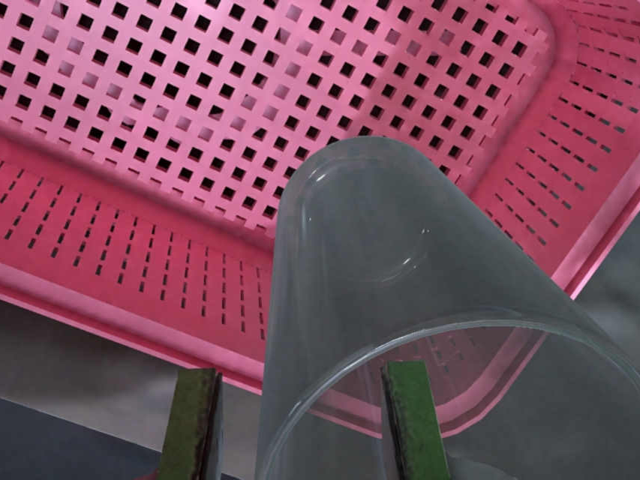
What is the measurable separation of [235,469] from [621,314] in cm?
14.8

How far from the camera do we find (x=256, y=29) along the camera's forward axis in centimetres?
21.9

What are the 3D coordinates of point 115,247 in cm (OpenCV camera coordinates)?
(-5.6, 0.2, 21.6)

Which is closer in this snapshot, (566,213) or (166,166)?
(566,213)

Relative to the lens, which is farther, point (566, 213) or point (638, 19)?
point (566, 213)

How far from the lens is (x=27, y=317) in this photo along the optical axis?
253 millimetres

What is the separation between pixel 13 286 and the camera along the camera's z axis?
0.193 metres

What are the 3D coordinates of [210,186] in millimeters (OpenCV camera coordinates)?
(-33, -16, 240)

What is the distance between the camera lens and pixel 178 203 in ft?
0.783

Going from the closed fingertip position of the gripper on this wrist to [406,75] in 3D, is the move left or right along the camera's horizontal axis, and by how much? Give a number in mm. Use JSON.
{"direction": "right", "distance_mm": 28}

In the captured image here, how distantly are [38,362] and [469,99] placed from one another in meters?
0.161

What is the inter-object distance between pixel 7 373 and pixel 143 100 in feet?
0.344

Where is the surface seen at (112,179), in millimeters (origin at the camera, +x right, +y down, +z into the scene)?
(-61, -18, 233)

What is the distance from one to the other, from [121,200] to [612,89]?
0.141 meters

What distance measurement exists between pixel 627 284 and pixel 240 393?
0.455 ft

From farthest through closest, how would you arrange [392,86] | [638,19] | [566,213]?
[392,86]
[566,213]
[638,19]

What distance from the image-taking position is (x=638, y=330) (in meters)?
0.279

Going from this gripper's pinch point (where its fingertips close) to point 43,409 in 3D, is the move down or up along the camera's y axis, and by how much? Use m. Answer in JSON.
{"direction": "down", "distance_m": 0.023}

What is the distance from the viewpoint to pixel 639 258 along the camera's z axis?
10.48 inches

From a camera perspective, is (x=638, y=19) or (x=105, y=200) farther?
(x=105, y=200)

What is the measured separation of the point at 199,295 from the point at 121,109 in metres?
0.057

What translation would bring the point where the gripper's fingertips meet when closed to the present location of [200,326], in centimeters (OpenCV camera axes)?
(-2.8, -1.1, 5.1)

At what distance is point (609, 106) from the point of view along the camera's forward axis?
0.209 meters

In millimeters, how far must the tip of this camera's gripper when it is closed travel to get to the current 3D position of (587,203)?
97

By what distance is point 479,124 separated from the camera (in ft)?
0.773

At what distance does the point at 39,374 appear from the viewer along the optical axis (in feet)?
0.860

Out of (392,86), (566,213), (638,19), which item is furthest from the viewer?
(392,86)
